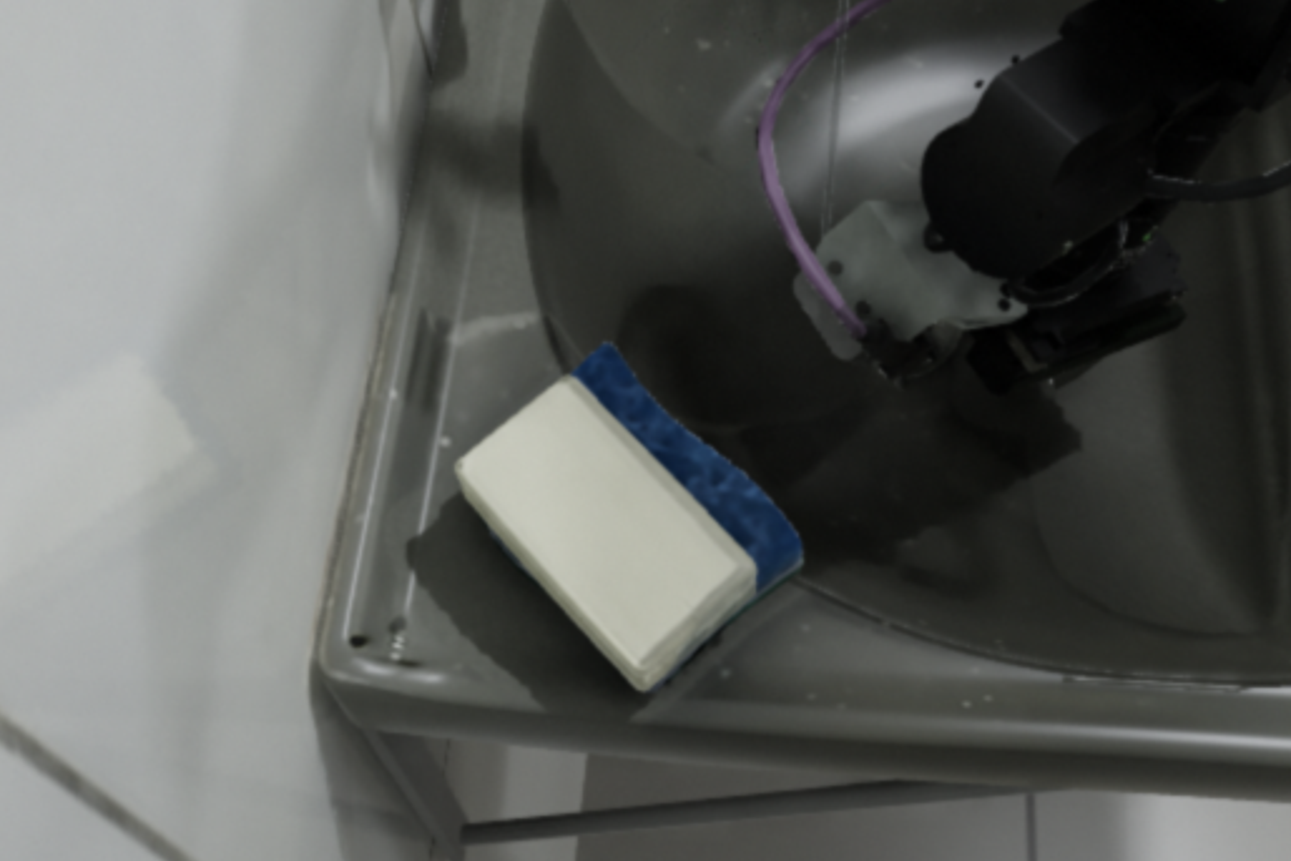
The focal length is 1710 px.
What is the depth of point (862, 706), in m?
0.543
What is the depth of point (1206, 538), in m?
0.740
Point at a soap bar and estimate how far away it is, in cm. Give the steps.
Pixel: (644, 556)
Opposite edges: (507, 419), (705, 637)
Size in the image = √((705 - 507)² + (637 - 419)²) = 294 px
Real size ≈ 9.4 cm
Distance from the camera = focal length × real size / size in the image = 1710 × 9.4 / 294 = 54.7 cm
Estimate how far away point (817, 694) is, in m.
0.547
